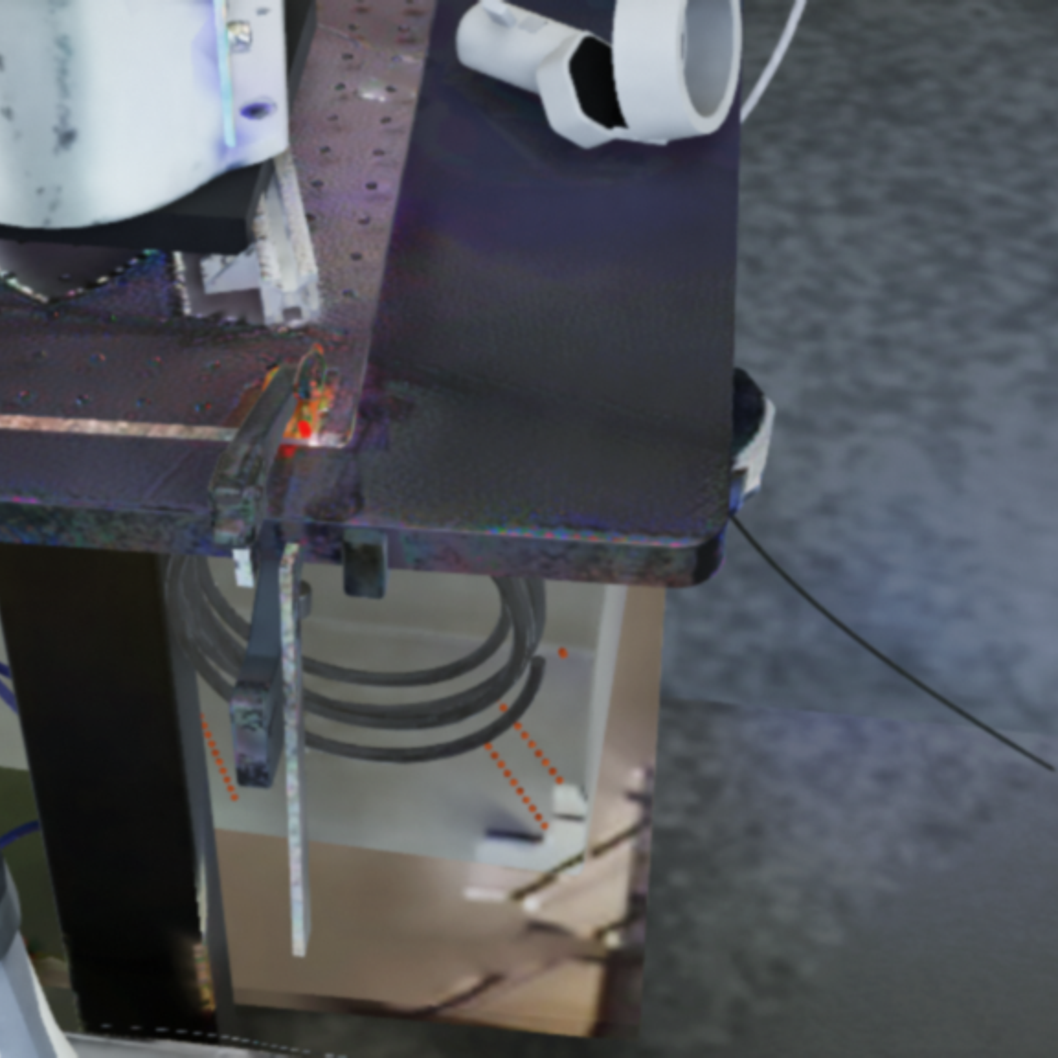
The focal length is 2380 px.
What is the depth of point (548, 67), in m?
1.08
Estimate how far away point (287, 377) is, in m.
0.96
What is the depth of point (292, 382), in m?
0.96
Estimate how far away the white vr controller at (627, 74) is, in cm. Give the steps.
Physical size ≈ 11.7 cm
Opposite edges: (487, 74), (737, 74)
Size in pixels = 737 - 487 = 250 px
Distance from the camera = focal length · physical size / size in pixels = 2380 · 11.7 / 250 = 111.4 cm
